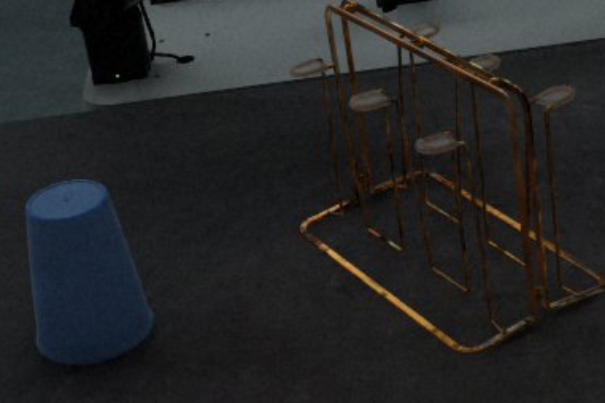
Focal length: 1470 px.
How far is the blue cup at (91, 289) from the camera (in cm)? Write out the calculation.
Real span ≈ 12.5 cm
Opposite edges: (81, 179), (98, 361)
Span in pixels = √((98 - 81)² + (361 - 179)²) = 183 px
Depth = focal length · real span / span in pixels = 1470 · 12.5 / 183 = 100.4 cm
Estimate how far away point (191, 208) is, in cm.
119.4
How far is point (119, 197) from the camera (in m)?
1.23
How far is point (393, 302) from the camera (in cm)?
103.1
